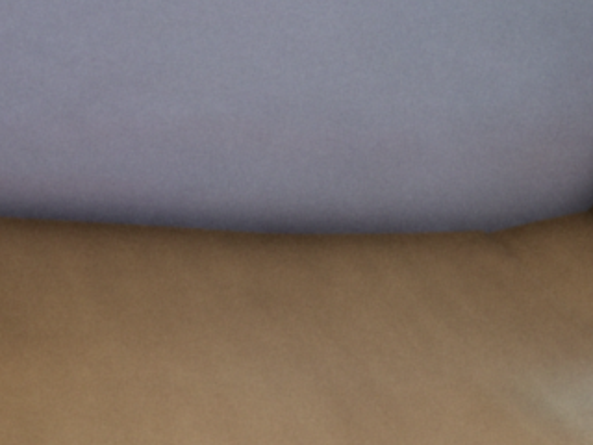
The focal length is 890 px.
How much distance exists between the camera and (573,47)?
0.495 feet

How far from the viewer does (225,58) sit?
0.127 m

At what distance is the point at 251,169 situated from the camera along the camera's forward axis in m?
0.138

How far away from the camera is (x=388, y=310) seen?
13.2cm

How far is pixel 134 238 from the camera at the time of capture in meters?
0.130

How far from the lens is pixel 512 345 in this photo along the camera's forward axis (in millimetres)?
131

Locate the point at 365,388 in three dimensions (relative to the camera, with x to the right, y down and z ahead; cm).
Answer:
(0.9, 2.1, 11.3)

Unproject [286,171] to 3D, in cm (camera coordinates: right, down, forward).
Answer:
(-0.2, -0.8, 14.0)

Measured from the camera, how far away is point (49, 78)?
118mm

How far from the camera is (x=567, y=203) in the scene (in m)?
0.170

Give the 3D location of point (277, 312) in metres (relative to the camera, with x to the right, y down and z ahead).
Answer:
(-0.003, 0.013, 0.123)

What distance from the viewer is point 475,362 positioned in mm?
124
